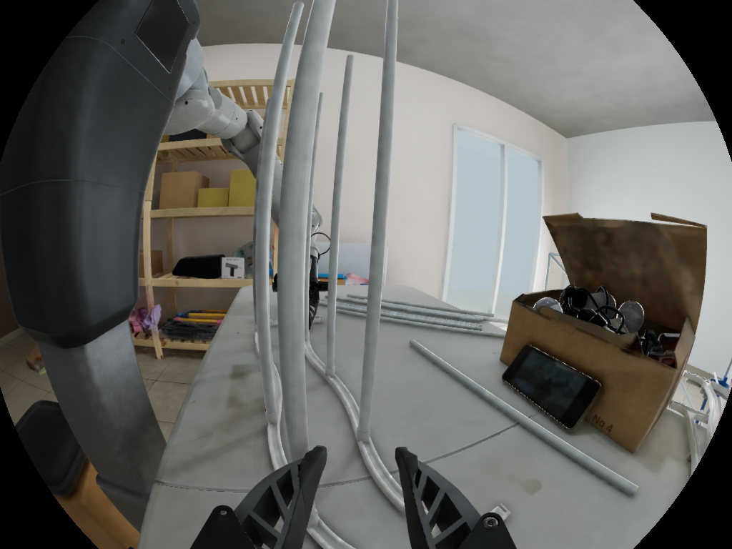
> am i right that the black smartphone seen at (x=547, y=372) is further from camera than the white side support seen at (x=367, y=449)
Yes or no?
yes
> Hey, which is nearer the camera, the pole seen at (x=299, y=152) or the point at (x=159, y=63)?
the pole seen at (x=299, y=152)
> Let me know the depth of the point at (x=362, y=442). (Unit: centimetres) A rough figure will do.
25 centimetres
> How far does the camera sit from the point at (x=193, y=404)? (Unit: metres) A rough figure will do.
0.27 metres
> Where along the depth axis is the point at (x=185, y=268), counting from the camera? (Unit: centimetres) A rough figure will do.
143 centimetres
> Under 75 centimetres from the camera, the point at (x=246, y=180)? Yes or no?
no
